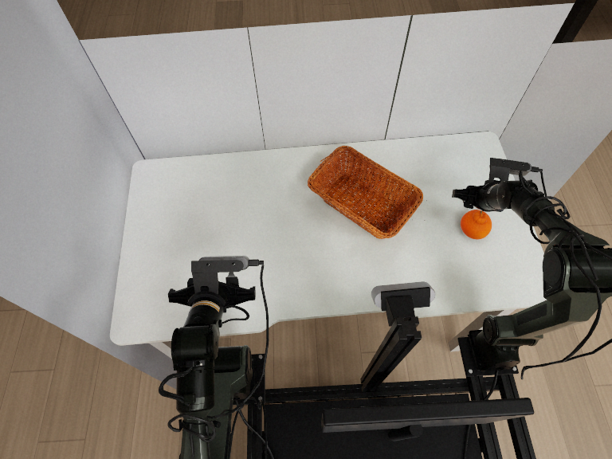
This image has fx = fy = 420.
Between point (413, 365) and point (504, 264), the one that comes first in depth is point (504, 264).
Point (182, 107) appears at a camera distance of 1194 mm.
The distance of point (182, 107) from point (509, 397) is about 1126 mm.
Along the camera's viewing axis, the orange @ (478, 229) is 1161 mm out.
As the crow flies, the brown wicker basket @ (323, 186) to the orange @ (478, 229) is 454 mm.
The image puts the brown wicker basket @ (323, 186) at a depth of 1258 mm.
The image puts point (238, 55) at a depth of 1060 mm.
